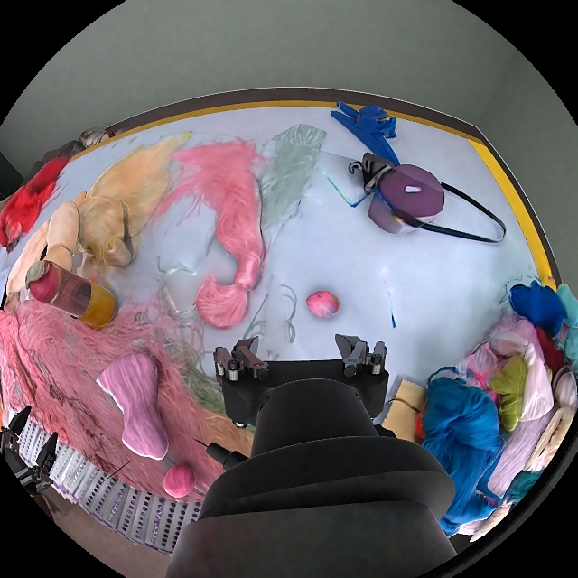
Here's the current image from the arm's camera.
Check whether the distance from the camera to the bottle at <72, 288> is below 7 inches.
no

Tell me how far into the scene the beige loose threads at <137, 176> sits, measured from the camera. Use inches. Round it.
18

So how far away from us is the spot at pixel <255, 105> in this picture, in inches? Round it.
23

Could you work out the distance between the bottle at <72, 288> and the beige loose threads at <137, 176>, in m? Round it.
0.36

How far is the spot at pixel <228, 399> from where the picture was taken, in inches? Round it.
4

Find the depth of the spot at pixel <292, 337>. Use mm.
345

